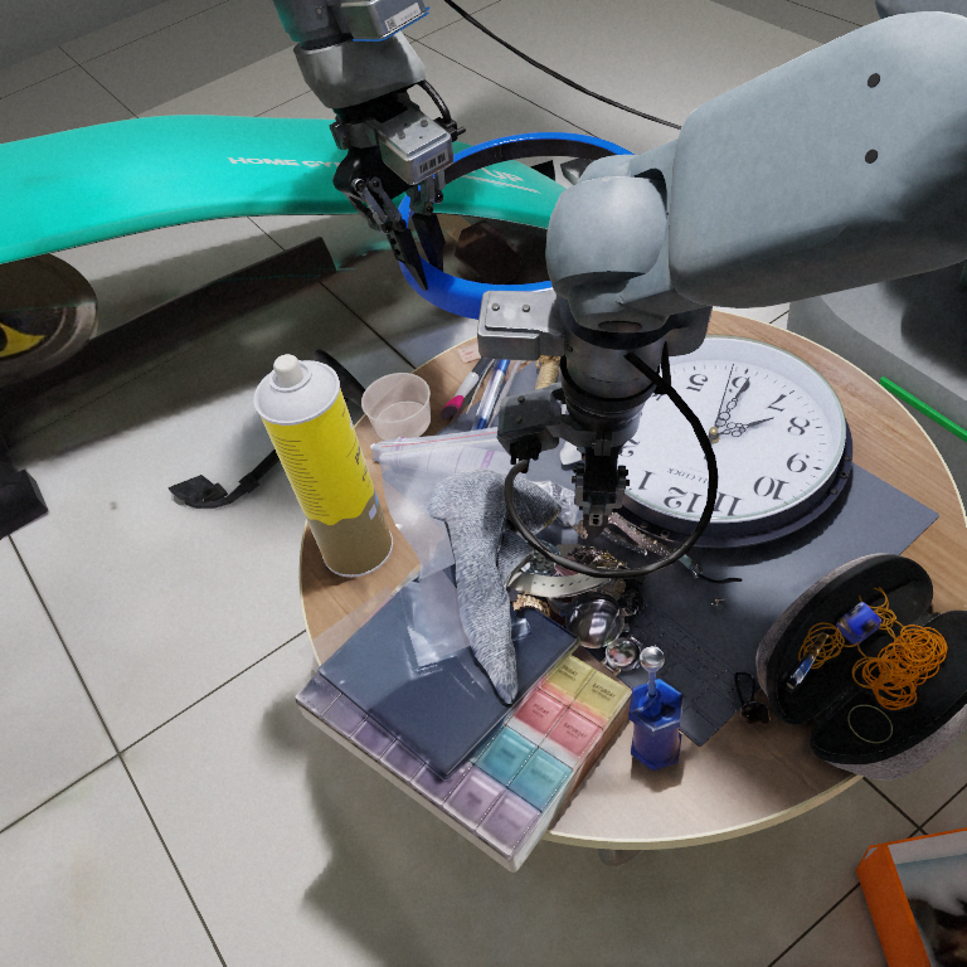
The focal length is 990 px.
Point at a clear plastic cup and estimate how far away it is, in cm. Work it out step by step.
Pixel: (411, 411)
Endpoints: (362, 409), (429, 403)
Size in pixels = sqrt((429 - 362)^2 + (409 - 403)^2) = 67 px
True size ≈ 6.8 cm
Distance from the camera = focal length * true size / size in pixels = 990 * 6.8 / 67 = 100.5 cm
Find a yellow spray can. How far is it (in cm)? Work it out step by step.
Pixel: (344, 539)
Endpoints: (289, 480), (361, 448)
Size in pixels = sqrt((361 - 289)^2 + (480 - 448)^2) = 79 px
True size ≈ 6.2 cm
Distance from the camera = focal length * true size / size in pixels = 990 * 6.2 / 79 = 77.7 cm
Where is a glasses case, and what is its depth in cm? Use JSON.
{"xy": [910, 601], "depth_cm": 77.6}
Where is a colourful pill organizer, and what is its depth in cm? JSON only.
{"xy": [553, 734], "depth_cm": 72.5}
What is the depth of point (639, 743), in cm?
71.8
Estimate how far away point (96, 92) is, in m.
2.260
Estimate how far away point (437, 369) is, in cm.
104.0
